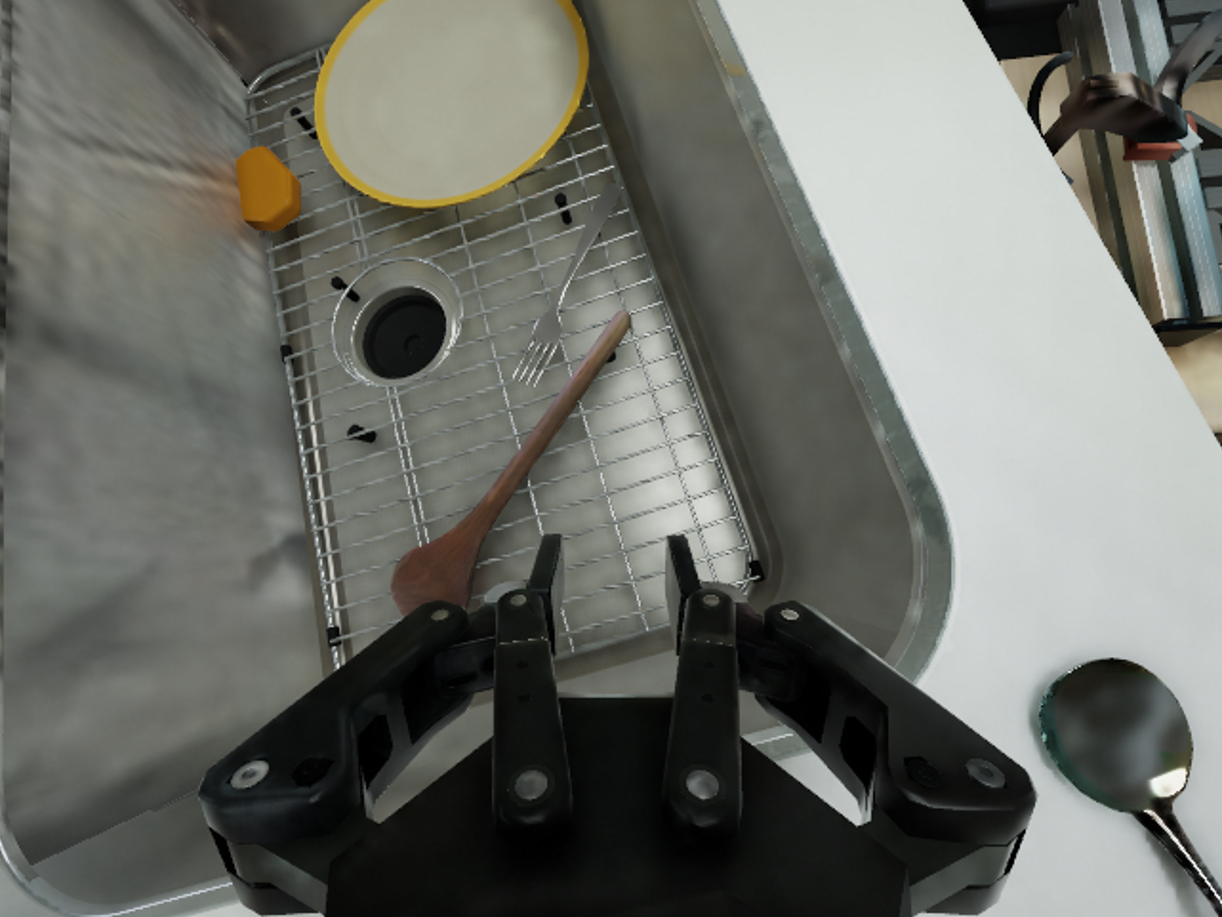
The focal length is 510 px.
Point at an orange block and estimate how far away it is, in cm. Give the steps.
Position in the image: (262, 172)
Edge pixels: (268, 149), (268, 230)
Size in the image = 230 - 149 = 81 px
True size ≈ 8.3 cm
Distance from the camera = focal length · true size / size in the image = 510 · 8.3 / 81 = 52.3 cm
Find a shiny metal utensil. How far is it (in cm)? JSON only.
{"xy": [1135, 721], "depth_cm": 15.4}
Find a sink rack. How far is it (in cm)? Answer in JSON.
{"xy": [336, 639], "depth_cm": 42.2}
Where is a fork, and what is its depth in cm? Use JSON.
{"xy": [599, 214], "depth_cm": 45.0}
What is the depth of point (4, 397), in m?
0.276
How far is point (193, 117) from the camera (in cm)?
46.7
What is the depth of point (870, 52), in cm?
21.0
